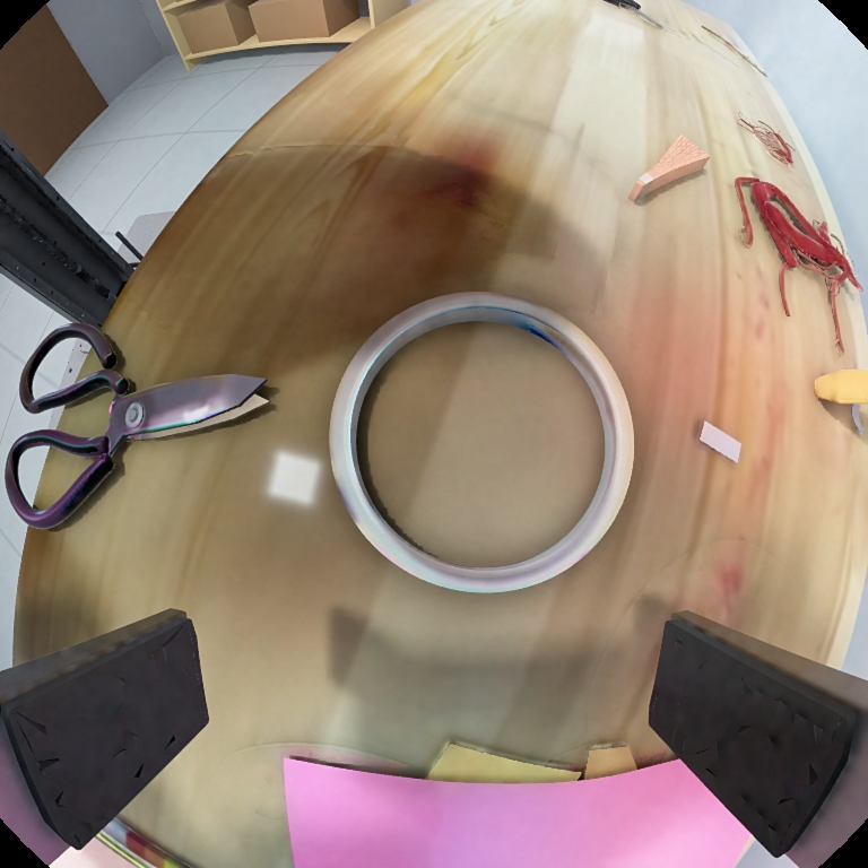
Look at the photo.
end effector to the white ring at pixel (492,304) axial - 5.3 centimetres
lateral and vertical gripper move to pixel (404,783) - left by 0.8 centimetres, down by 6.0 centimetres
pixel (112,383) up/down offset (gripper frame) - up by 7.2 centimetres
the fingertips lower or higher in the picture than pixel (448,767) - higher
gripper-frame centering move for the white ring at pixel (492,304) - right by 2.0 centimetres, up by 9.4 centimetres
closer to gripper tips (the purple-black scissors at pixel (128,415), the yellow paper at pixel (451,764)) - the yellow paper
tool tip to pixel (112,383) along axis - 5.2 centimetres
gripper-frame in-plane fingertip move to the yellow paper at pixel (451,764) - right by 0.7 centimetres, down by 5.3 centimetres
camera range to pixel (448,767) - 9.5 centimetres
